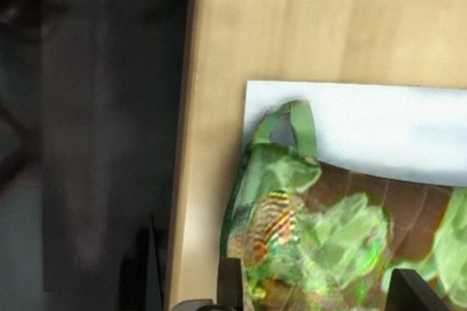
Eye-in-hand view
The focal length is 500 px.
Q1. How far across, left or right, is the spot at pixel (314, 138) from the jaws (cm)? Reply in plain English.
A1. Measured sideways from the fingers, the position of the spot at pixel (314, 138) is 1.4cm to the right.

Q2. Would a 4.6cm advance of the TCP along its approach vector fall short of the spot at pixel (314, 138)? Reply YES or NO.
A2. YES

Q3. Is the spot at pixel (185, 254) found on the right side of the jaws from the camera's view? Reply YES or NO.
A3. NO

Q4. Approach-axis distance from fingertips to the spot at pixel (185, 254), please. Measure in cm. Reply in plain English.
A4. The along-axis distance from the fingertips to the spot at pixel (185, 254) works out to 9.9cm.

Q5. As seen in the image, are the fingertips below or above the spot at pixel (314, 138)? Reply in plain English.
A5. In the image, the fingertips are below the spot at pixel (314, 138).

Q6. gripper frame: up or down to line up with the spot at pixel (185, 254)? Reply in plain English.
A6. For pointing at the spot at pixel (185, 254), the required vertical shift in gripper coordinates is down.

